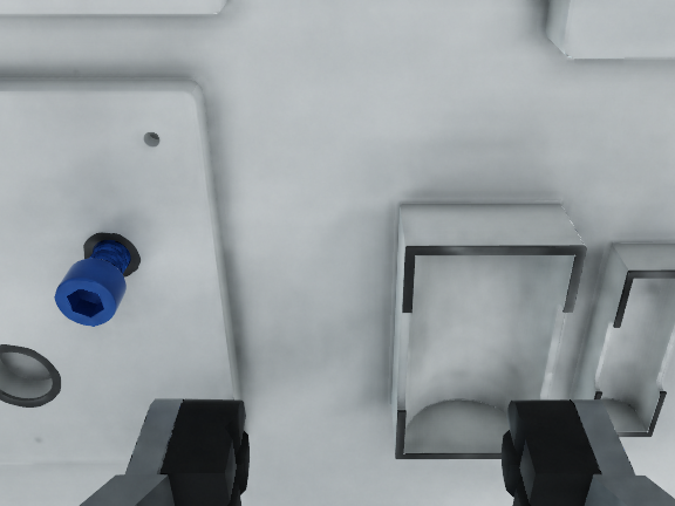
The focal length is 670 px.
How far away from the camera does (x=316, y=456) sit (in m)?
0.205

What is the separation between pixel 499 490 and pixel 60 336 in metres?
0.141

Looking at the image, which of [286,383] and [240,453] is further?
[286,383]

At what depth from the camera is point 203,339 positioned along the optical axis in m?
0.170

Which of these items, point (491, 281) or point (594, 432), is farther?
point (491, 281)

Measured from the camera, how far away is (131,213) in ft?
0.495

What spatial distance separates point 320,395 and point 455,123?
88 millimetres

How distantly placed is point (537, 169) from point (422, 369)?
0.062 meters

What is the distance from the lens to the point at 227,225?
16.2 cm

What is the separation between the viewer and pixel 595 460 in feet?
0.318

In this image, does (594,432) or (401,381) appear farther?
(401,381)

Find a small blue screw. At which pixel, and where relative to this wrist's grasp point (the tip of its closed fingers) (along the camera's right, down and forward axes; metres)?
[74, 295], offset (-0.063, -0.020, 0.028)

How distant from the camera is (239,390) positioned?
0.620ft

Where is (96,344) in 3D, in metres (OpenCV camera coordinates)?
(-0.061, 0.023, 0.171)

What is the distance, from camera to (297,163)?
0.153 meters

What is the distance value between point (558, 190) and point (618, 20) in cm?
4.4

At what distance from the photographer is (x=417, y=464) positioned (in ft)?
0.678

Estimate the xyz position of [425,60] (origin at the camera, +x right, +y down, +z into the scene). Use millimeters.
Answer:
(19, -41, 140)
